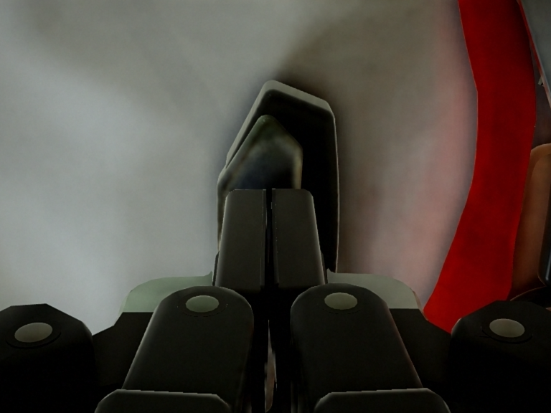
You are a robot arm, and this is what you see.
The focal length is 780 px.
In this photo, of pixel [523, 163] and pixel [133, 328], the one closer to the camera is pixel [133, 328].
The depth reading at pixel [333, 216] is 14.8 centimetres.
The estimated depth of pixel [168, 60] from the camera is 15.5 centimetres.
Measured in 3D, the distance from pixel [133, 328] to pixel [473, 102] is 9.1 centimetres.
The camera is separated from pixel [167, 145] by 16.0 centimetres.
